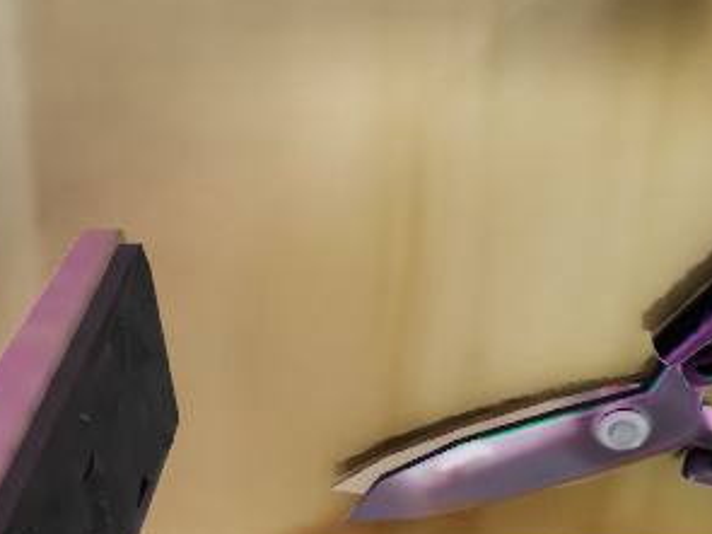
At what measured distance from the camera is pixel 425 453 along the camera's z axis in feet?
0.86

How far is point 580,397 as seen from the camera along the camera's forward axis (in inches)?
9.89

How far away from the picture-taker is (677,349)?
234mm

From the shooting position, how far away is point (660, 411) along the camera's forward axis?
0.816 feet

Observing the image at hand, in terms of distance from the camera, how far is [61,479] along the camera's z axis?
0.12 metres

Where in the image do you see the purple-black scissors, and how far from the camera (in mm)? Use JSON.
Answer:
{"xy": [442, 467], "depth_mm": 261}
